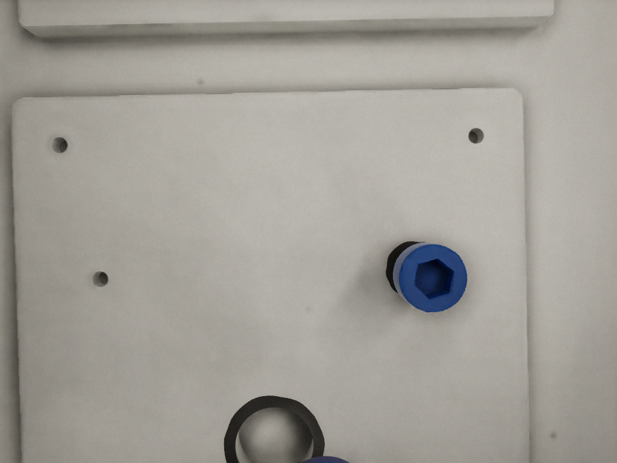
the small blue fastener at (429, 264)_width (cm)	1.4
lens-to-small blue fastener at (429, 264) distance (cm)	11.4
